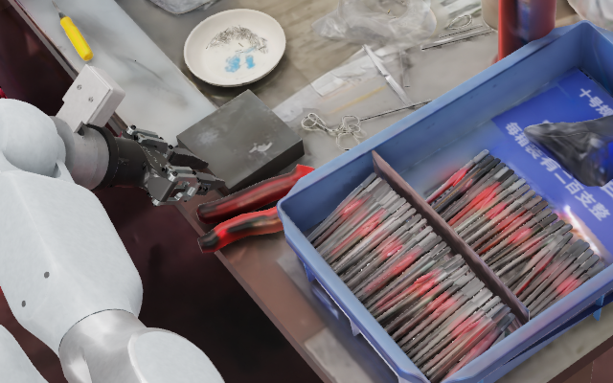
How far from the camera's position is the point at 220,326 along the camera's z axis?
7.401ft

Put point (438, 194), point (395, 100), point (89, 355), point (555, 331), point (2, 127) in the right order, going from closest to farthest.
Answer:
point (89, 355)
point (2, 127)
point (555, 331)
point (438, 194)
point (395, 100)

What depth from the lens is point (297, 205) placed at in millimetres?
1520

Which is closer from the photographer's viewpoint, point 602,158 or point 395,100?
point 602,158

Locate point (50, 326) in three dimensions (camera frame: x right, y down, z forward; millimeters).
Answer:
(-204, 108, 1155)

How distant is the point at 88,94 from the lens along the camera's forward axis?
134.8cm

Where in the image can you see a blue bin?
[473,94]

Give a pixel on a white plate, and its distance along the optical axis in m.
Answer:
[224,65], 1.720 m

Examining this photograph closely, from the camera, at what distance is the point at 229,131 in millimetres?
1630

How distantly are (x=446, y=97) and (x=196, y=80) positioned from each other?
0.32 metres

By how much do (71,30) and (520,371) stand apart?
0.69 metres

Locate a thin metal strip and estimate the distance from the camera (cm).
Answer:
(549,273), 147.8 cm

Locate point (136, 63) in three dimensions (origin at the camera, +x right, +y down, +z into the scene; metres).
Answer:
(-0.203, -0.153, 1.732)

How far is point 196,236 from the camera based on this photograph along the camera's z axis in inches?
92.94

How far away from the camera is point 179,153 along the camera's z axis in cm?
153.3

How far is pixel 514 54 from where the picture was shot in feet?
5.22

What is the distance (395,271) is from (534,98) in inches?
12.06

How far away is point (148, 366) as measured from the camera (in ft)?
3.48

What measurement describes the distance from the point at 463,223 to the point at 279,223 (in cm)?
19.8

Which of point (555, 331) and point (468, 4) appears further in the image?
point (468, 4)
